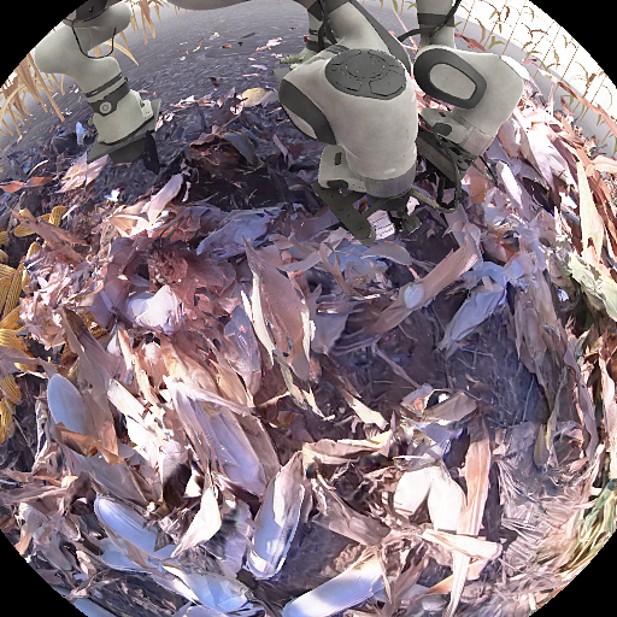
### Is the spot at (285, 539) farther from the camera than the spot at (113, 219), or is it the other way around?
the spot at (113, 219)

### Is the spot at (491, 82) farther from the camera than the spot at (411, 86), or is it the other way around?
the spot at (491, 82)

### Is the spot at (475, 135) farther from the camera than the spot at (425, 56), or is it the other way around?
the spot at (475, 135)

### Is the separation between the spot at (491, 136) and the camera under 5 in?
no

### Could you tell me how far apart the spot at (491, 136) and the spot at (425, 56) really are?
7 in

